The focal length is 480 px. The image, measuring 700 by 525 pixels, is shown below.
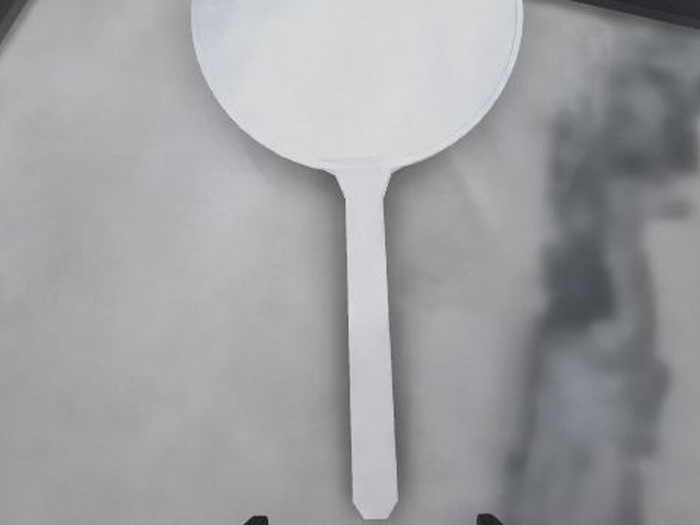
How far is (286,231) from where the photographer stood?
179 mm

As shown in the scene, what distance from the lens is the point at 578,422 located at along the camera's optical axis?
153mm

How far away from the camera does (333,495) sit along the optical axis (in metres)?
0.153

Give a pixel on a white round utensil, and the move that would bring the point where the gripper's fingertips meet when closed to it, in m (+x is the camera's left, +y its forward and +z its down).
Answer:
(327, 104), offset (0.013, 0.094, -0.117)

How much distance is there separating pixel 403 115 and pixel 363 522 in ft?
0.466

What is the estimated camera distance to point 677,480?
0.146 meters

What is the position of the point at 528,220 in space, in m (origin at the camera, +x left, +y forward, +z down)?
(-0.066, 0.173, -0.015)

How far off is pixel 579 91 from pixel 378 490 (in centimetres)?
16.7

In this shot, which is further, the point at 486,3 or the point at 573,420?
the point at 486,3

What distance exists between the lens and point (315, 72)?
0.634 ft

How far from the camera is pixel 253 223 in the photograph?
18.1 cm

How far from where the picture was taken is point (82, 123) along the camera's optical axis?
199 millimetres

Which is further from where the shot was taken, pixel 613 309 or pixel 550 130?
pixel 550 130

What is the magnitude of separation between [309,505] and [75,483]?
3.00 inches

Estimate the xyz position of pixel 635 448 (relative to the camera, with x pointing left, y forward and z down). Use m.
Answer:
(-0.092, 0.149, 0.060)

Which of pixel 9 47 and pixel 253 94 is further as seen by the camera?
pixel 9 47

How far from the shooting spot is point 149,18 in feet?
0.694

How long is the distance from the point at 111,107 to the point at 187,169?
0.145ft
